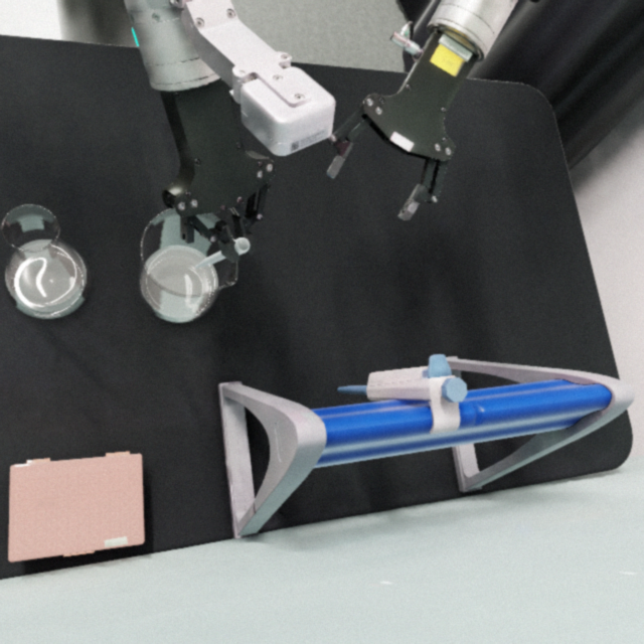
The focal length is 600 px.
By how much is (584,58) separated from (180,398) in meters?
1.028

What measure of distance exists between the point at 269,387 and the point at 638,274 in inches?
33.80

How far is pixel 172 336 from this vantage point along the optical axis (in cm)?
67.1

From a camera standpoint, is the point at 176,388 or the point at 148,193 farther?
the point at 148,193

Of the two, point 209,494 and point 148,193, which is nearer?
point 209,494

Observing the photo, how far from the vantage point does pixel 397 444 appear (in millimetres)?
472

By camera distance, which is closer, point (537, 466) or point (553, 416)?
point (553, 416)

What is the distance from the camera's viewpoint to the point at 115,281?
0.666 metres

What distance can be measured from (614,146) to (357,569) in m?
1.150

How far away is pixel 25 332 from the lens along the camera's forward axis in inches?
24.56

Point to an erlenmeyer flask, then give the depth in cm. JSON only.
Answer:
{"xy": [57, 292], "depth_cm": 59.0}

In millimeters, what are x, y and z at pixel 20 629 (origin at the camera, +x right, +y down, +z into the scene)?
(-162, 165, 321)

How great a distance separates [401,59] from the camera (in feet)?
6.055

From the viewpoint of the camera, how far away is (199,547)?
60.4 centimetres

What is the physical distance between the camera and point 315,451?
16.42 inches

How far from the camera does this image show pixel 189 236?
473mm

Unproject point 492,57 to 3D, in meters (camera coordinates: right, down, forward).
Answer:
(0.401, -0.621, 1.407)

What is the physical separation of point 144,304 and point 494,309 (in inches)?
18.11

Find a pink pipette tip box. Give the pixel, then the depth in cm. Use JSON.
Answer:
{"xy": [46, 516], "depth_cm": 54.0}
